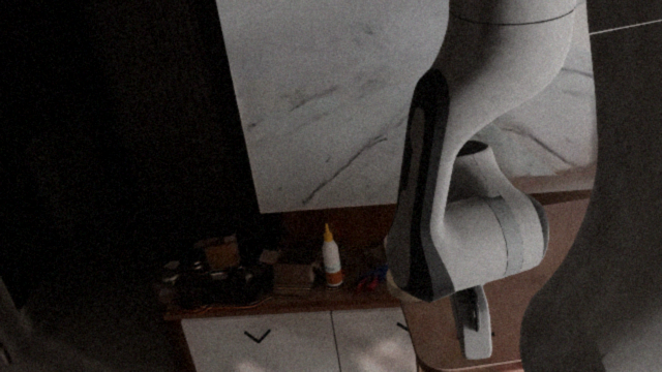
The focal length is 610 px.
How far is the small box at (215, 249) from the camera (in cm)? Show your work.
Physical size: about 11.6 cm
Edges: (213, 236), (219, 267)
Size in the image = sqrt((219 - 213)^2 + (267 - 236)^2) = 32 px
Depth = focal length * physical size / size in the image = 610 * 11.6 / 32 = 221.1 cm
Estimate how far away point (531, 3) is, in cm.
49.6
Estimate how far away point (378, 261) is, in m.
2.162
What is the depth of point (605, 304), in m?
0.339
